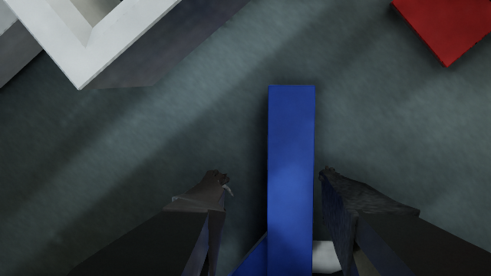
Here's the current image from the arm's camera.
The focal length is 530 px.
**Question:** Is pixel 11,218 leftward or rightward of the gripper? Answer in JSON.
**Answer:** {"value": "left"}

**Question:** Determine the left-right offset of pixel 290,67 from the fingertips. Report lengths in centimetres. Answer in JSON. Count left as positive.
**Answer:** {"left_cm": -0.5}

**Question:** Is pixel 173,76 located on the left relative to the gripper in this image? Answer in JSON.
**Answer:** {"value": true}

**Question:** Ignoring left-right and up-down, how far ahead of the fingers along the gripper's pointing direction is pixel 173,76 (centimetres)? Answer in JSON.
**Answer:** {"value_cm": 2.7}

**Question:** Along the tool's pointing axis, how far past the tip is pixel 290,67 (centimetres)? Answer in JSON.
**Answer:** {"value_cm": 2.5}

